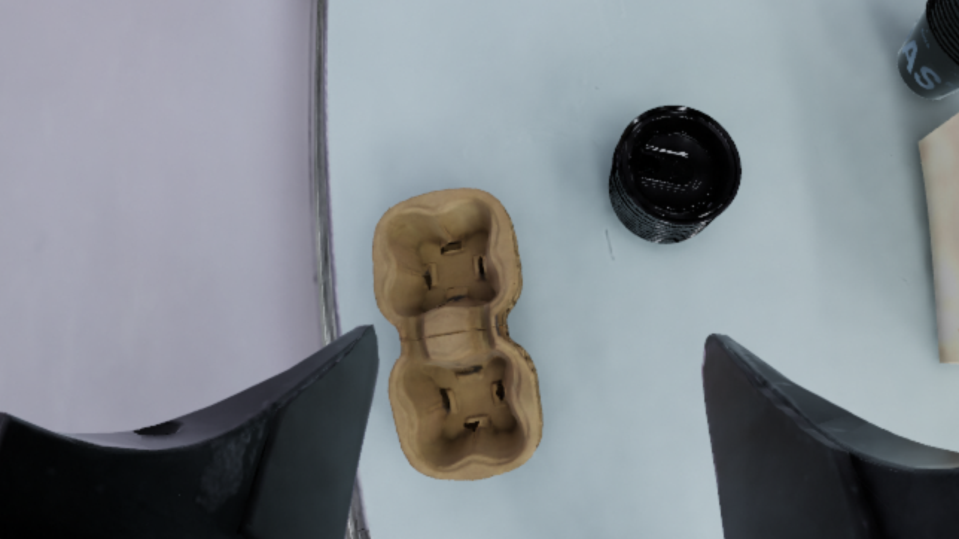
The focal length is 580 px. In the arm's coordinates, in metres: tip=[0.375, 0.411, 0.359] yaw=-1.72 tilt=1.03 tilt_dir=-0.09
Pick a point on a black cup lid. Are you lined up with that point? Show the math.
Black cup lid: at (697, 158)
Spot straight below the gripper: (582, 345)
Error right in the picture ≈ 0.086 m
Error up in the picture ≈ 0.137 m
Picture right, in the arm's axes = (cos(yaw), sin(yaw)) = (cos(-1.72), sin(-1.72)) = (-0.149, -0.989)
Picture up, in the arm's axes = (-sin(yaw), cos(yaw)) = (0.989, -0.149)
Move = error right × picture right + error up × picture up = 0.086 × (-0.149, -0.989) + 0.137 × (0.989, -0.149) = (0.123, -0.105) m
New position = tip + move = (0.375, 0.411) + (0.123, -0.105) = (0.498, 0.306) m
Length of the move = √(0.123² + (-0.105)²) = 0.162 m
Lined up (within 0.02 m)? 0.162 ≥ 0.02, so no
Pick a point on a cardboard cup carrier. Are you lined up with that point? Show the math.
Cardboard cup carrier: at (435, 431)
Spot straight below the gripper: (582, 345)
Error right in the picture ≈ -0.112 m
Error up in the picture ≈ -0.069 m
Picture right, in the arm's axes = (cos(yaw), sin(yaw)) = (cos(-1.72), sin(-1.72)) = (-0.149, -0.989)
Picture up, in the arm's axes = (-sin(yaw), cos(yaw)) = (0.989, -0.149)
Move = error right × picture right + error up × picture up = -0.112 × (-0.149, -0.989) + (-0.069) × (0.989, -0.149) = (-0.052, 0.121) m
New position = tip + move = (0.375, 0.411) + (-0.052, 0.121) = (0.323, 0.532) m
Length of the move = √((-0.052)² + 0.121²) = 0.132 m
Lined up (within 0.02 m)? 0.132 ≥ 0.02, so no
